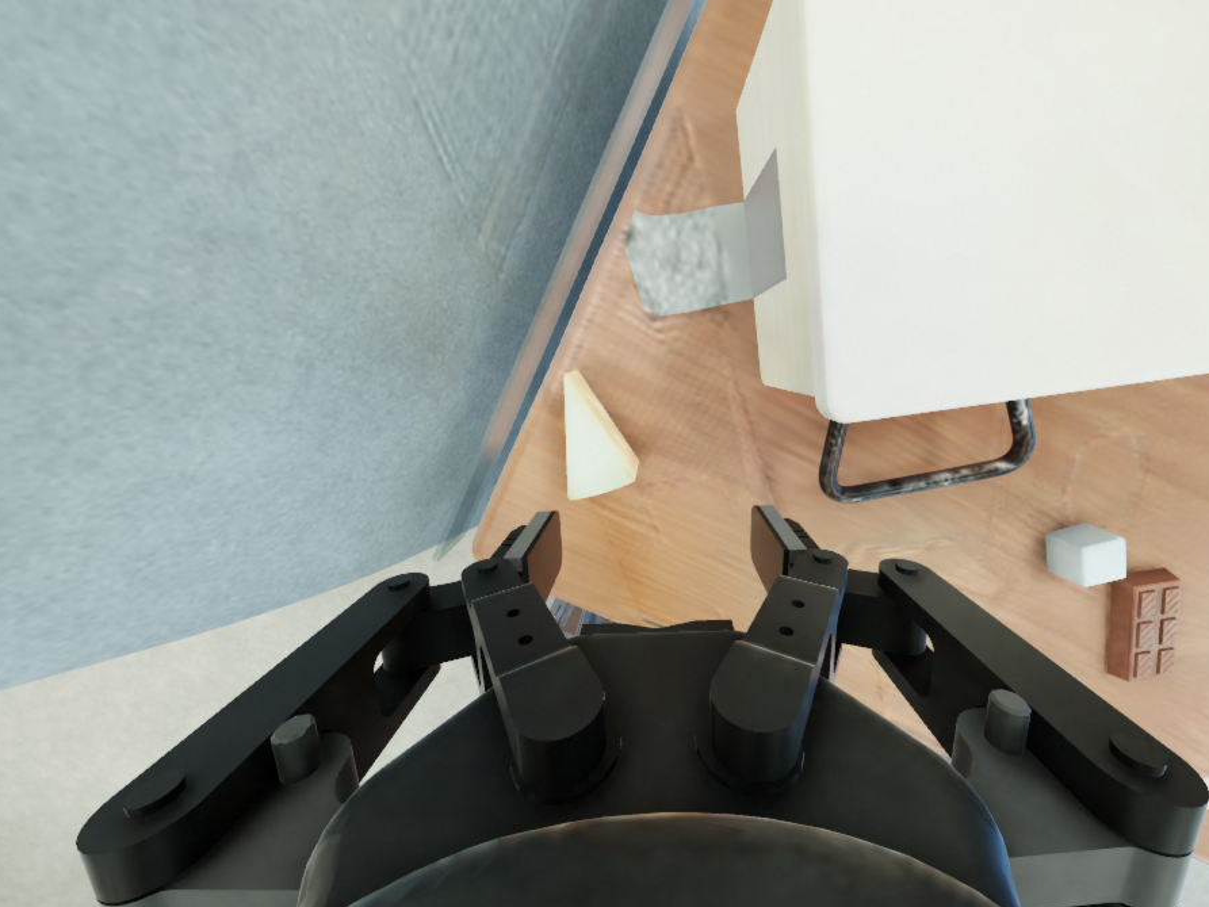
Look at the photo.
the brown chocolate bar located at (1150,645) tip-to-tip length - 68 mm
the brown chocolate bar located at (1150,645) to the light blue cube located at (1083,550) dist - 92 mm
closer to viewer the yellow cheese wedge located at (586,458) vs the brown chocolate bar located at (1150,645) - the yellow cheese wedge
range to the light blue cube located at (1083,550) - 226 mm
